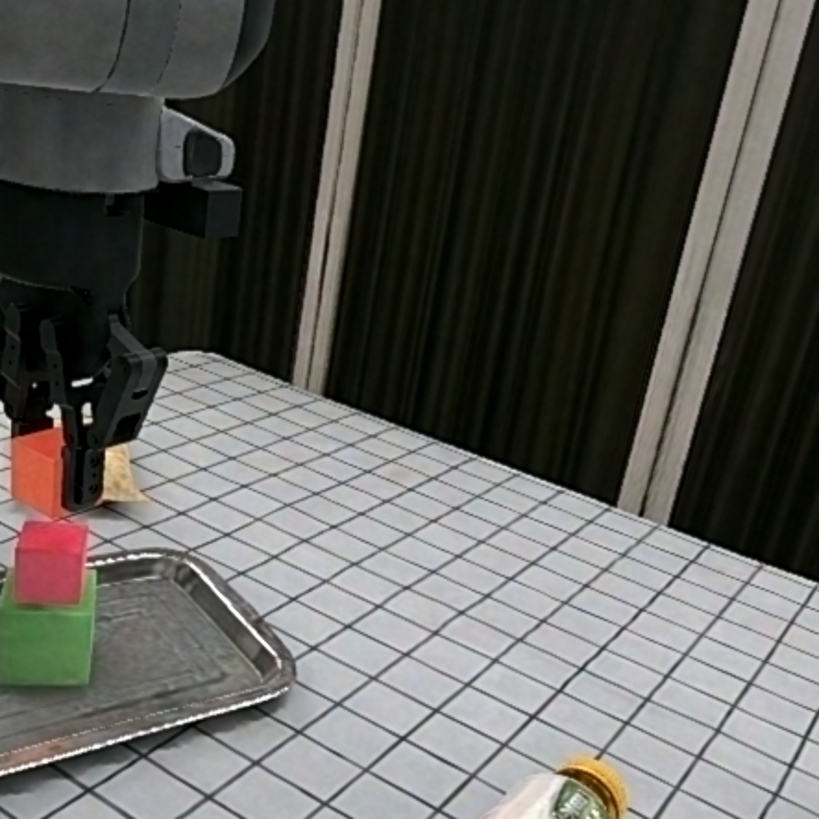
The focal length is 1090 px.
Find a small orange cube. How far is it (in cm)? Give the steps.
Position in the image: (45, 490)
Edges: (34, 433), (42, 513)
Apparent size = √((42 − 34)² + (513 − 433)²) = 80 px
Physical size ≈ 4.4 cm
Distance = focal length × physical size ÷ apparent size = 1090 × 4.4 ÷ 80 = 60.0 cm
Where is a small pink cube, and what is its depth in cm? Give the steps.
Position in the image: (37, 570)
Edges: (48, 604), (53, 521)
Apparent size = √((53 − 48)² + (604 − 521)²) = 83 px
Physical size ≈ 4.7 cm
Distance = focal length × physical size ÷ apparent size = 1090 × 4.7 ÷ 83 = 61.7 cm
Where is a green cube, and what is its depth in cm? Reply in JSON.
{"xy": [21, 640], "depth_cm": 60.9}
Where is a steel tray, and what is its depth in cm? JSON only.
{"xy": [163, 649], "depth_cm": 67.6}
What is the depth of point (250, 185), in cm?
145.9
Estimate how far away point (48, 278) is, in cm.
51.7
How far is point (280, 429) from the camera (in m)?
1.051
